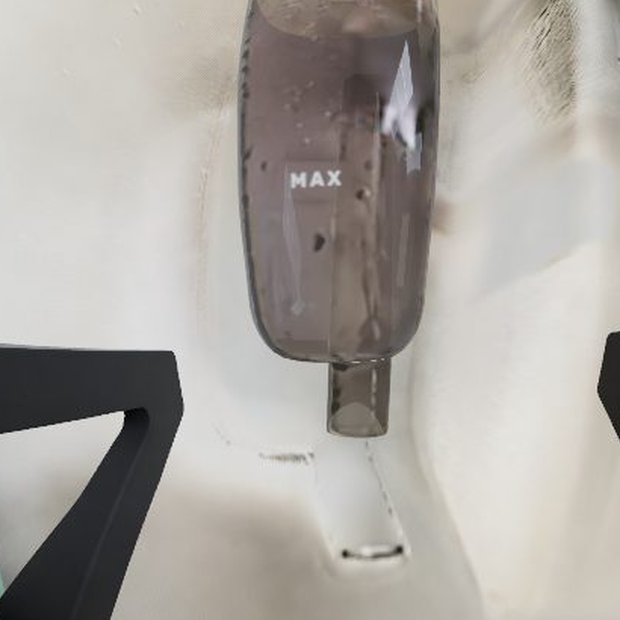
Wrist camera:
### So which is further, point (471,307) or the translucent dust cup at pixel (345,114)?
point (471,307)

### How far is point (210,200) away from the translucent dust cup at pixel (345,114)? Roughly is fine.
5 in

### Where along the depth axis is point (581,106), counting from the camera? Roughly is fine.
6 in

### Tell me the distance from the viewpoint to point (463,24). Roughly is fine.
10 in

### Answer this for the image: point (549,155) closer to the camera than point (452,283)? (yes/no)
yes

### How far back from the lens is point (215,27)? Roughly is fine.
10 in

